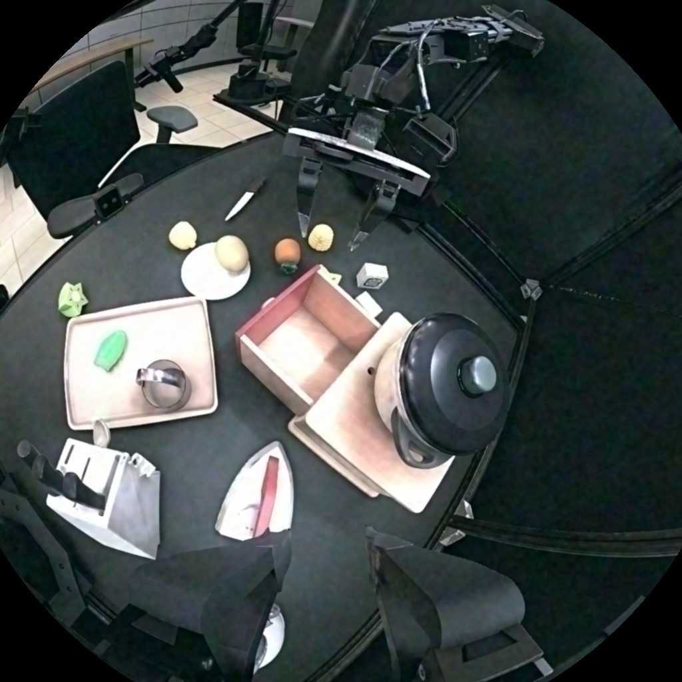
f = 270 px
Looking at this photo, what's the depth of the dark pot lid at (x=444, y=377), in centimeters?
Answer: ~18.7 centimeters
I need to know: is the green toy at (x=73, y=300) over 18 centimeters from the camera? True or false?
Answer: True
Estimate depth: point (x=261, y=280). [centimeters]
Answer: ~37.0 centimeters
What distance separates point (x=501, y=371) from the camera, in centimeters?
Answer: ~21.0 centimeters
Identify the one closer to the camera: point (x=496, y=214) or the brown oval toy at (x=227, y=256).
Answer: The brown oval toy at (x=227, y=256)
